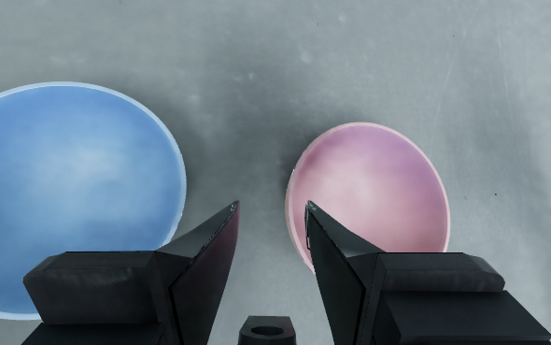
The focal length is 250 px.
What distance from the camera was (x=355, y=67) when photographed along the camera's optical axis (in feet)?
1.058

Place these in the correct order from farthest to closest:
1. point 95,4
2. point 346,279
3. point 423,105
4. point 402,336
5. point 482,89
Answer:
point 482,89
point 423,105
point 95,4
point 346,279
point 402,336

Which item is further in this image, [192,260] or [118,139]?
[118,139]

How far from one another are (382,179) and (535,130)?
30.2cm

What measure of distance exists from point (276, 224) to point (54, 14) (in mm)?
303

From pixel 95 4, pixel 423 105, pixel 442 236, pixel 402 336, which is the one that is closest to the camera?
pixel 402 336

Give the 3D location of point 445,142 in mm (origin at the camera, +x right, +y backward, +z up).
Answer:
(224, -328, 39)

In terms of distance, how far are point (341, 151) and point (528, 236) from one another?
0.291 m

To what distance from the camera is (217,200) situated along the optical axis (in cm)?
24.9

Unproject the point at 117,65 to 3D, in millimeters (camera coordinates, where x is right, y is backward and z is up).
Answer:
(-158, -258, 106)

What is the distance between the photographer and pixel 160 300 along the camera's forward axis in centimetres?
6.2

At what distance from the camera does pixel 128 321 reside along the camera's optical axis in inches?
2.40

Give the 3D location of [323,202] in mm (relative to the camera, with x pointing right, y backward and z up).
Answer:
(52, -270, -32)

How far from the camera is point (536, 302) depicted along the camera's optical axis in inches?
11.96

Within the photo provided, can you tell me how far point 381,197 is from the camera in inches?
10.69

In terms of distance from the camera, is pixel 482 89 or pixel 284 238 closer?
pixel 284 238

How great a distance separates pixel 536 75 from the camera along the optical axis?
399 millimetres

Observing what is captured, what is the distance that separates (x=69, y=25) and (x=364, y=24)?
34.0 centimetres

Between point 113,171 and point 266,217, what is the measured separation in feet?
0.482

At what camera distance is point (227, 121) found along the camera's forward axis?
27.0cm

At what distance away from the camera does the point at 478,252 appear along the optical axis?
301mm

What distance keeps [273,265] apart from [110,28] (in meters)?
0.291

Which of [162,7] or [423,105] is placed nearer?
[162,7]
